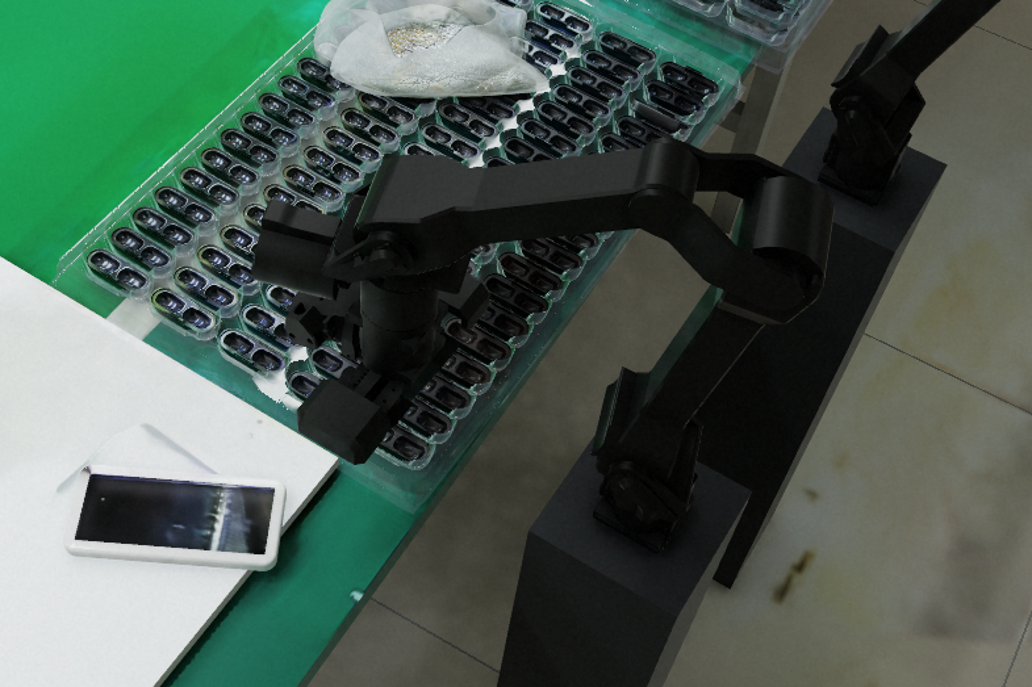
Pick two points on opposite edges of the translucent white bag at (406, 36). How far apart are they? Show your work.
True size ≈ 20.9 cm
Edge pixels: (314, 39), (524, 34)
Apparent size = √((524 - 314)² + (39 - 34)²) = 210 px
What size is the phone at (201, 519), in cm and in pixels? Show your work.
True size ≈ 16.8 cm
Edge pixels: (71, 509), (282, 526)
Apparent size = √((282 - 71)² + (526 - 509)²) = 212 px
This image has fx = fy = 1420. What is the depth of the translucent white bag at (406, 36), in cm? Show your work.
Depth = focal length × true size / apparent size = 1420 × 20.9 / 210 = 141.3 cm
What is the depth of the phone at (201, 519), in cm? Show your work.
Depth = focal length × true size / apparent size = 1420 × 16.8 / 212 = 112.5 cm
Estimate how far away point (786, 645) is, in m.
1.954
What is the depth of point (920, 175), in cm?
143.4
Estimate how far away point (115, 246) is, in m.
1.292
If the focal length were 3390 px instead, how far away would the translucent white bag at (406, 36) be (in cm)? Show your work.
Depth = focal length × true size / apparent size = 3390 × 20.9 / 210 = 337.4 cm
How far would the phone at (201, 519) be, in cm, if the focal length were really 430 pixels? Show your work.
Depth = focal length × true size / apparent size = 430 × 16.8 / 212 = 34.1 cm
